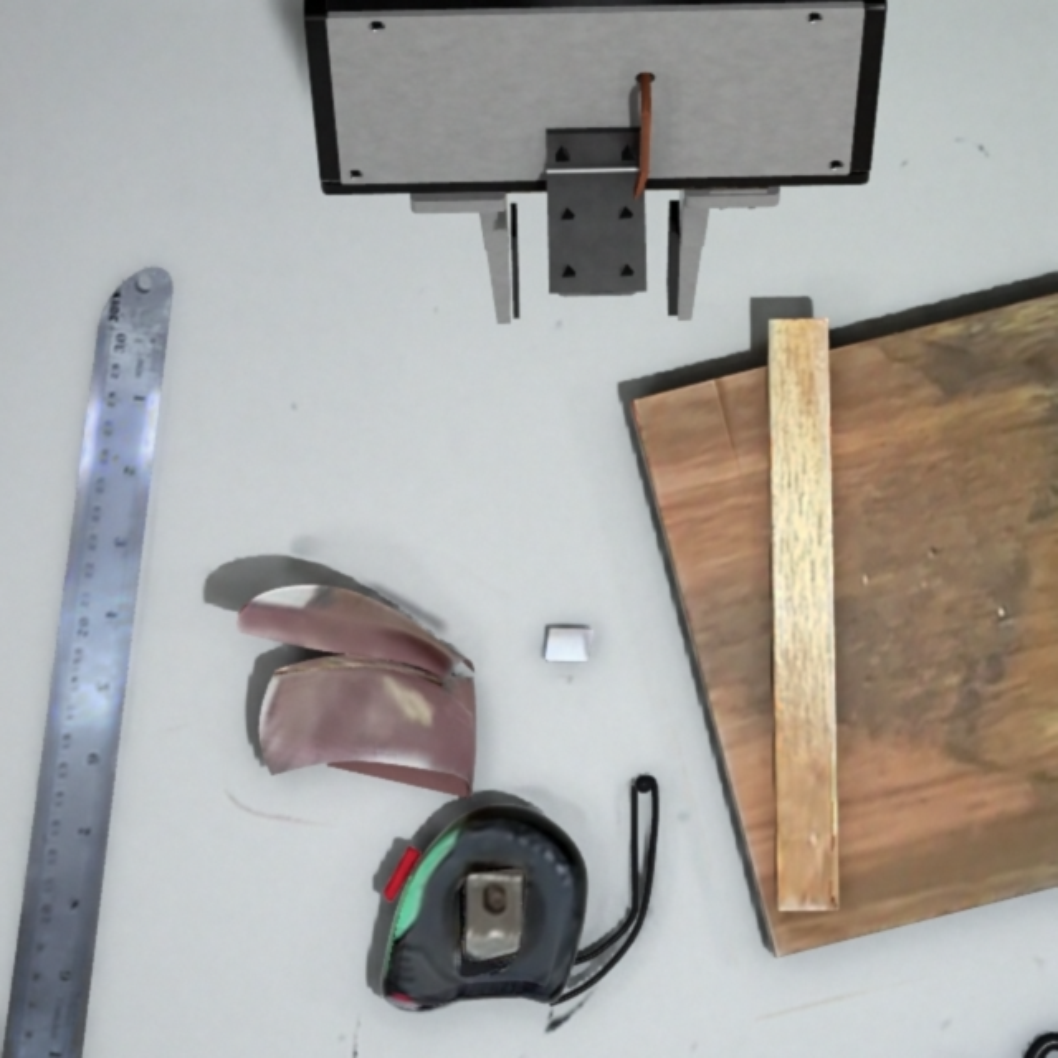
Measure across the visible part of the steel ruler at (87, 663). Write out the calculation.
Actual span ≈ 2.6 cm
Endpoints: (54, 659), (128, 668)
Apparent span = sqrt((128 - 54)^2 + (668 - 659)^2) = 75 px
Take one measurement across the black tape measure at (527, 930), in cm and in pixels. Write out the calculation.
Actual span ≈ 6.8 cm
Endpoints: (502, 803), (542, 1003)
Apparent span = sqrt((542 - 502)^2 + (1003 - 803)^2) = 204 px
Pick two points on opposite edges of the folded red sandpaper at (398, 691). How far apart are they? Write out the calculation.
Actual span ≈ 7.0 cm
Endpoints: (272, 677), (476, 701)
Apparent span = sqrt((476 - 272)^2 + (701 - 677)^2) = 205 px
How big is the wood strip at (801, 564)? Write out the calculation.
Actual span ≈ 20.0 cm
Endpoints: (797, 319), (808, 910)
Apparent span = sqrt((808 - 797)^2 + (910 - 319)^2) = 591 px
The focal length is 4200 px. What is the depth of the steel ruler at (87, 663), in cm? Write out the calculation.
Distance = focal length * actual span / apparent span = 4200 * 2.6 / 75 = 145.6 cm
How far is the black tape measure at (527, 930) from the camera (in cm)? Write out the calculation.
Distance = focal length * actual span / apparent span = 4200 * 6.8 / 204 = 140.0 cm
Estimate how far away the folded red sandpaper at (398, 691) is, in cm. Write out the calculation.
Distance = focal length * actual span / apparent span = 4200 * 7.0 / 205 = 143.4 cm
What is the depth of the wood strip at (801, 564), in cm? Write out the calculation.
Distance = focal length * actual span / apparent span = 4200 * 20.0 / 591 = 142.1 cm
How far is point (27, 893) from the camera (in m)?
1.438
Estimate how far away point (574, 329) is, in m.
1.456
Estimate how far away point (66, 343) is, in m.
1.458
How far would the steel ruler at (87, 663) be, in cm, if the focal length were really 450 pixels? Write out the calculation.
Distance = focal length * actual span / apparent span = 450 * 2.6 / 75 = 15.6 cm
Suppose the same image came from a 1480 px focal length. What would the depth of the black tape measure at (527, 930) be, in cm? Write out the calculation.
Distance = focal length * actual span / apparent span = 1480 * 6.8 / 204 = 49.3 cm
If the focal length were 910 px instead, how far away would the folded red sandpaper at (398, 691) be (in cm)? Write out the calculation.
Distance = focal length * actual span / apparent span = 910 * 7.0 / 205 = 31.1 cm
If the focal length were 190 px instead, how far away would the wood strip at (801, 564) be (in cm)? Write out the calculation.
Distance = focal length * actual span / apparent span = 190 * 20.0 / 591 = 6.4 cm
